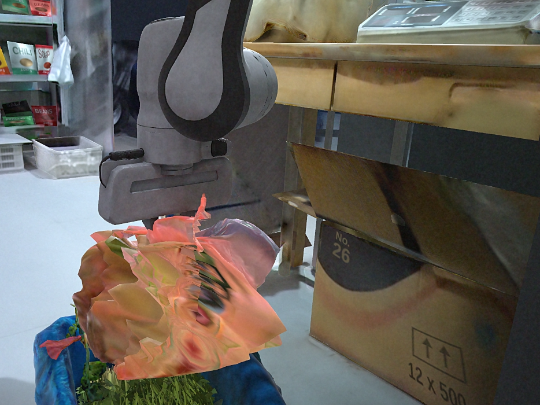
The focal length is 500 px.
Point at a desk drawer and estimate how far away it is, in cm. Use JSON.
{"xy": [406, 92], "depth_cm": 74.9}
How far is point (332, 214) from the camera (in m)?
1.142
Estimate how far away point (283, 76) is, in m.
0.948
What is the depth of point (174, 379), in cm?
90.4
